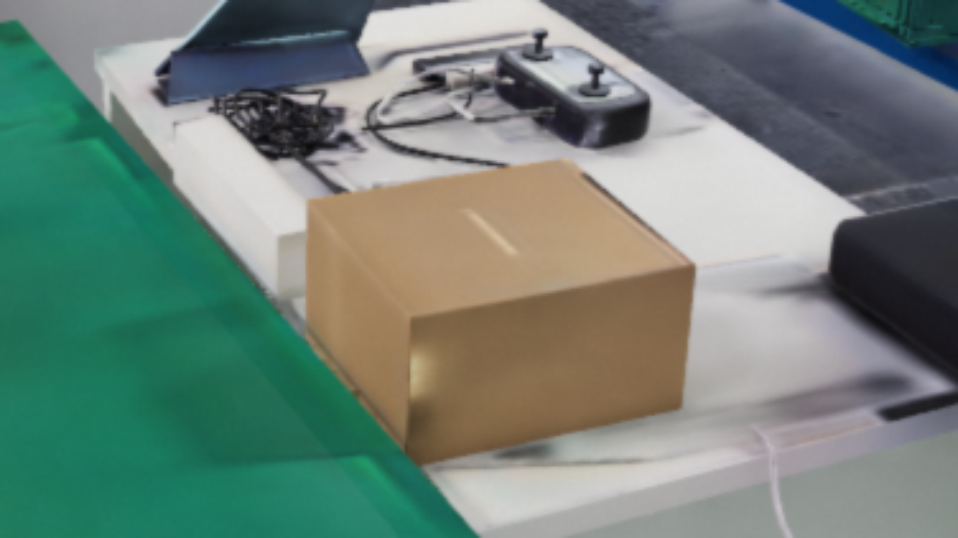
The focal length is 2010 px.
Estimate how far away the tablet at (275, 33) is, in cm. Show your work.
Real span ≈ 21.6 cm
Opposite edges: (173, 49), (366, 20)
Span in the image = √((366 − 173)² + (49 − 20)²) = 195 px
Distance from the camera = focal length × real span / span in the image = 2010 × 21.6 / 195 = 222.6 cm
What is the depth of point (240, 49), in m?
2.159
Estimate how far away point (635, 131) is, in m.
2.047
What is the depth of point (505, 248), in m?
1.551
